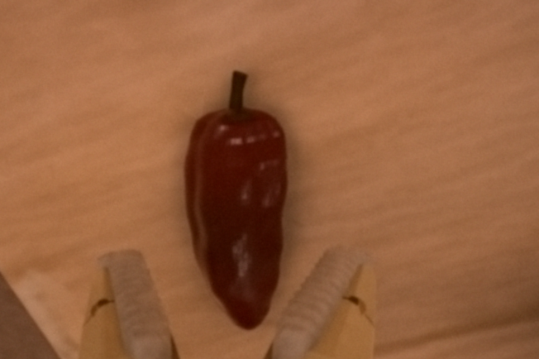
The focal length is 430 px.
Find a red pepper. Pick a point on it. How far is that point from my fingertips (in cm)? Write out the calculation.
Where the fingertips would meet: pixel (236, 276), depth: about 17.9 cm
Red pepper: pixel (237, 139), depth: about 19.2 cm
Ahead = object depth - fingertip depth = 19.2 - 17.9 = 1.3 cm
Right of the fingertips: about 0.0 cm
Down from the fingertips: about -5.9 cm
Straight-line distance = sqrt(ahead^2 + right^2 + down^2) = sqrt(1.3^2 + 0.0^2 + (-5.9)^2) = 6.0 cm
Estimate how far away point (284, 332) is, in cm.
9.9
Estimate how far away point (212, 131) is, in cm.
19.4
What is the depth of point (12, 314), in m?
0.814
